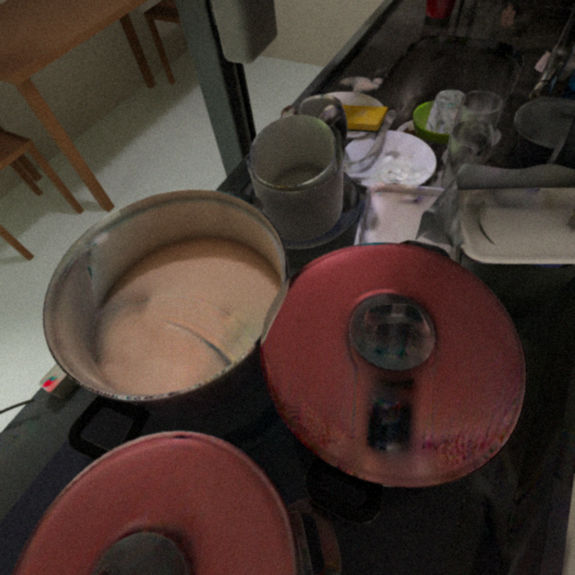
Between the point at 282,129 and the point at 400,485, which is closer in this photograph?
the point at 400,485

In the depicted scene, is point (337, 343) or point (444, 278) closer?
point (337, 343)

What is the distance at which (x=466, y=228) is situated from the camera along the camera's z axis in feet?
1.58

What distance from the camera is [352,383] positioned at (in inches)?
12.29

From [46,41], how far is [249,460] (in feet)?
6.57

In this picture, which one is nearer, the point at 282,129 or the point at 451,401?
the point at 451,401

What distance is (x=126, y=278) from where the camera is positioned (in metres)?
0.53

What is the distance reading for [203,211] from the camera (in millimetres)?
515

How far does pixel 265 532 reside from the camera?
28.4 cm

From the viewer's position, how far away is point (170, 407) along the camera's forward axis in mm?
396

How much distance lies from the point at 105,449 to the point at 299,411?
206mm

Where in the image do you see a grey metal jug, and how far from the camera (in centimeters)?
(285,139), 63.3 centimeters

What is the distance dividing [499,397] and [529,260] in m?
0.20

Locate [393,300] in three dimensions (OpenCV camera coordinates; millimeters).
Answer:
(95, 12, 339)

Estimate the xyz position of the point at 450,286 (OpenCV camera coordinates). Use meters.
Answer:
(0.157, -0.001, 0.361)

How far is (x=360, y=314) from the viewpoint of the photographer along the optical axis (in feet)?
1.10

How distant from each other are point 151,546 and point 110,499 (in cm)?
5.7

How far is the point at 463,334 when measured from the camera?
12.97 inches
